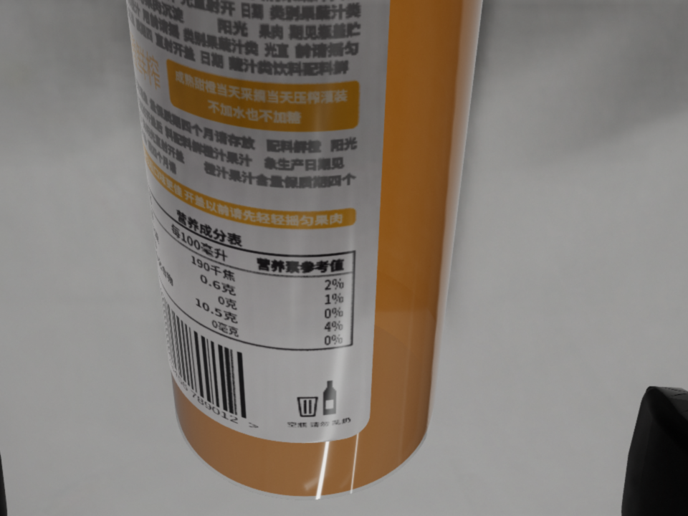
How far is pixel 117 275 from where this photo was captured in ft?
0.707

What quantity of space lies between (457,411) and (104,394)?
0.289ft

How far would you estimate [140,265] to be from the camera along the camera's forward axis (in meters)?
0.213

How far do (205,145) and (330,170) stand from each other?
18 mm

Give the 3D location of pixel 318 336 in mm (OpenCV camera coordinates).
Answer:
(-4, 12, 151)

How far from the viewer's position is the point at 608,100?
7.12 inches

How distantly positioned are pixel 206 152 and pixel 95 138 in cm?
6.8

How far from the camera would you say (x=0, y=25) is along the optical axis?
179 millimetres

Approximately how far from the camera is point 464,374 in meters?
0.227

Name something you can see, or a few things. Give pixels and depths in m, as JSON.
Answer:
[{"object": "orange juice bottle", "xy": [311, 125], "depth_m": 0.127}]

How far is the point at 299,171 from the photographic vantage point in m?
0.132

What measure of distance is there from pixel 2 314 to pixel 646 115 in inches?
5.91

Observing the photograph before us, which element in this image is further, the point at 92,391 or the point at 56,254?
the point at 92,391

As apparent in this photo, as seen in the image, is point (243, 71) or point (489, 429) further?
point (489, 429)

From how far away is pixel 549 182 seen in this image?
0.632ft

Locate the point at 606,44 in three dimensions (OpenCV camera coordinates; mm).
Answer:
(47, -38, 174)

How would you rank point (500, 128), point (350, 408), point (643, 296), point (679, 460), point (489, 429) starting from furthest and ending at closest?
point (489, 429)
point (643, 296)
point (500, 128)
point (350, 408)
point (679, 460)

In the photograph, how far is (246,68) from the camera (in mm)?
123
